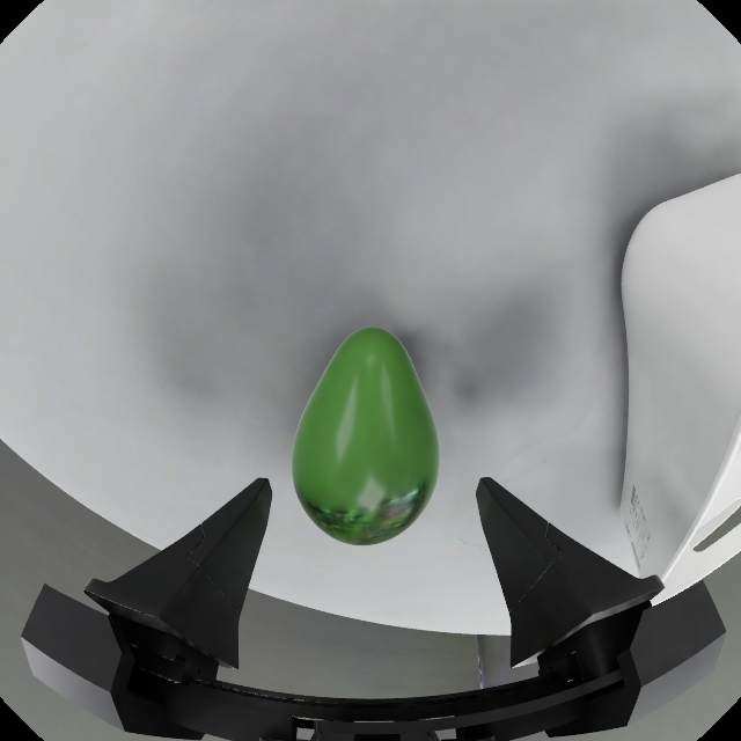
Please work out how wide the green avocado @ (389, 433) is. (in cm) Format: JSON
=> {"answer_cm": 5.0}
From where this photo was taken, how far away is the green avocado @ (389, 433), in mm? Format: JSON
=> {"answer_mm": 104}
